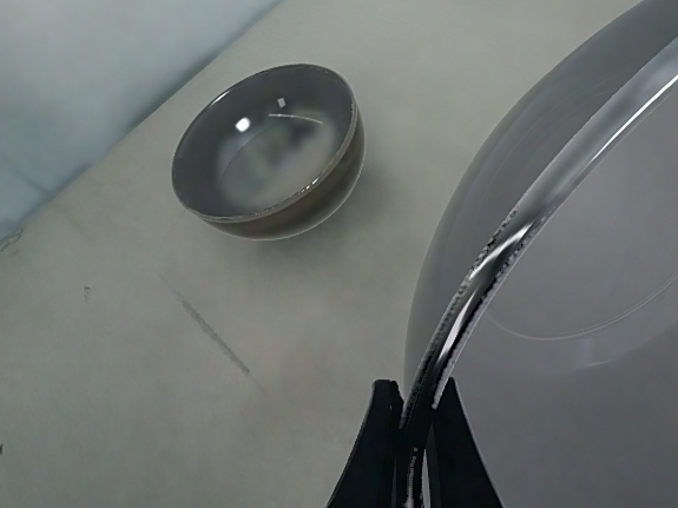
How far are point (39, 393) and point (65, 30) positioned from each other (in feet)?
0.986

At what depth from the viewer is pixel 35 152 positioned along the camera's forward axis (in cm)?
51.3

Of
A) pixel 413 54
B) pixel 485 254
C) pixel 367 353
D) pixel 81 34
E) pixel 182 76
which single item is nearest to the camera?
pixel 485 254

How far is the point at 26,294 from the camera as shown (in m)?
0.478

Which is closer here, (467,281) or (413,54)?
(467,281)

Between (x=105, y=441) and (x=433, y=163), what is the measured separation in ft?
0.950

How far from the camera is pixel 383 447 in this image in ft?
0.335

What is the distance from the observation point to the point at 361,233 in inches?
14.32

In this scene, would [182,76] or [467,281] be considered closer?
[467,281]

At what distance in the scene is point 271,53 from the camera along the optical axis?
528 millimetres

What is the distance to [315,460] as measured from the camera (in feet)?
0.966

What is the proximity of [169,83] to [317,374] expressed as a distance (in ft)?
1.219

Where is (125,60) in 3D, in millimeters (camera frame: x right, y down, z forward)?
(-194, -182, 517)

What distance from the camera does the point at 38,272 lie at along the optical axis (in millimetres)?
488

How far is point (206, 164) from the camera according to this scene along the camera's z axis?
39.8cm

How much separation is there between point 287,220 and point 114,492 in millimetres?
197

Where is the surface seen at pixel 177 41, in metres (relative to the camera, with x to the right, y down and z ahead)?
(-0.154, -0.210, 0.536)

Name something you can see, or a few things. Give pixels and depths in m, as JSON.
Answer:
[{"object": "small grey bowl", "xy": [315, 147], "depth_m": 0.379}]
